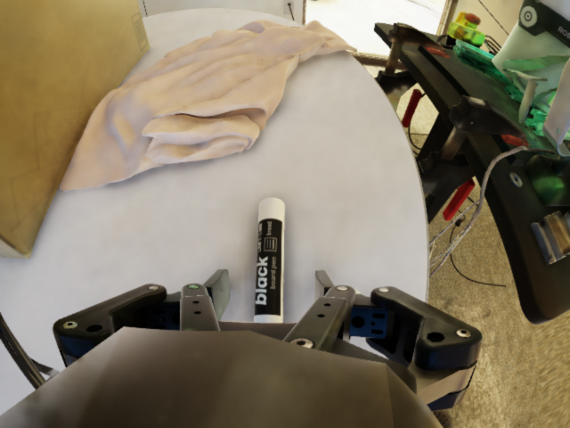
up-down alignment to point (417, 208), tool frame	Up by 4.7 cm
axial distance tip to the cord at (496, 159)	3.0 cm
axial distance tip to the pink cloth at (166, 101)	10.7 cm
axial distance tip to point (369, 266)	1.5 cm
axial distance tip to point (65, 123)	6.7 cm
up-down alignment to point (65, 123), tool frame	Up by 14.9 cm
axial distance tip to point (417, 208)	4.3 cm
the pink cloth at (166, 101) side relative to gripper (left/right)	Left
